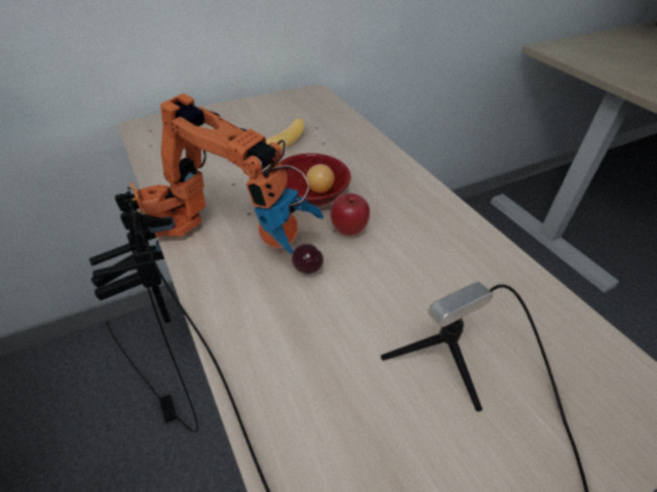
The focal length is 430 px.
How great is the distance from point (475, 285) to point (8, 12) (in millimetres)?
1098

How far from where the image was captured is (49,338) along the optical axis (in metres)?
1.508

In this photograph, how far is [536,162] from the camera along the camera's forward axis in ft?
7.485

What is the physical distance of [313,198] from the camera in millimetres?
832

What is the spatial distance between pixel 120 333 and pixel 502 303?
1323 millimetres

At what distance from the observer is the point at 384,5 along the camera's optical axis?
1.328 m

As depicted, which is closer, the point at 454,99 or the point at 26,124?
the point at 26,124

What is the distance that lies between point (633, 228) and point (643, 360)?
5.586 ft

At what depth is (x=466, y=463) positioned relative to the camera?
53.8 centimetres

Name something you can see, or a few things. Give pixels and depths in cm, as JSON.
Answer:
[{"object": "red apple", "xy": [348, 213], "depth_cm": 78.6}, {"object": "round yellow fruit", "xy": [318, 183], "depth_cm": 89.3}, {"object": "plum", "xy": [308, 259], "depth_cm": 72.3}]

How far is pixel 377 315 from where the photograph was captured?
701 millimetres

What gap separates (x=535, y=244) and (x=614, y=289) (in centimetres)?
34.7

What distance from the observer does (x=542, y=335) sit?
0.681 meters

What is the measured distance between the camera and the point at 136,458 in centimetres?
123.3

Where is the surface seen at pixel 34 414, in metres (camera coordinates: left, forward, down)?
(0.891, 1.317, 0.512)

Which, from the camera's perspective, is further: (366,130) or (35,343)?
(35,343)

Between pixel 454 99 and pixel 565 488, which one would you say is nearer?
pixel 565 488

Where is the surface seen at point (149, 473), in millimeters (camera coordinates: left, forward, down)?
(497, 1206, 631)
